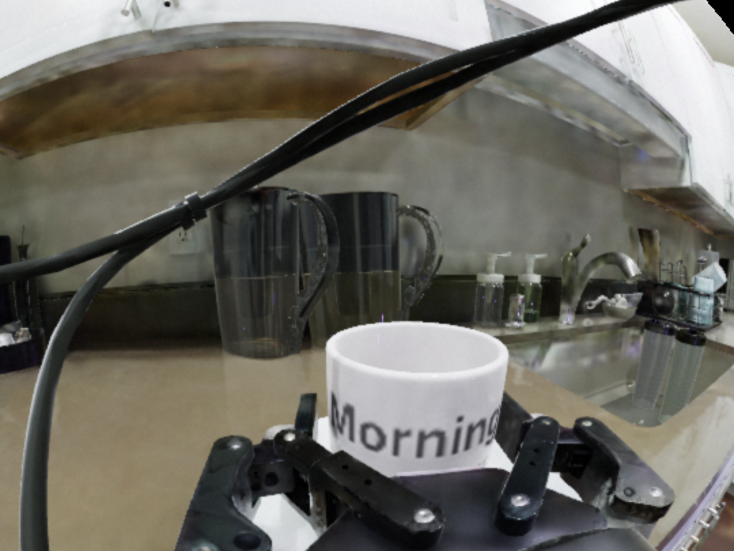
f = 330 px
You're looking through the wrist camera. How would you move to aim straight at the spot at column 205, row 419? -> 16.9 cm to the left / 8.8 cm down
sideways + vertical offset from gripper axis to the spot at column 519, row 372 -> 22.2 cm to the right / 8.7 cm down
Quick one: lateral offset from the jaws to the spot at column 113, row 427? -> 26.4 cm to the left
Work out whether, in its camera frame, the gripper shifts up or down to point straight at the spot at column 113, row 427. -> down
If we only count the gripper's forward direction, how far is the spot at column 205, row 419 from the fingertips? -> 12.2 cm
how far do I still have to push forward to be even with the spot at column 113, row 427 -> 8.4 cm
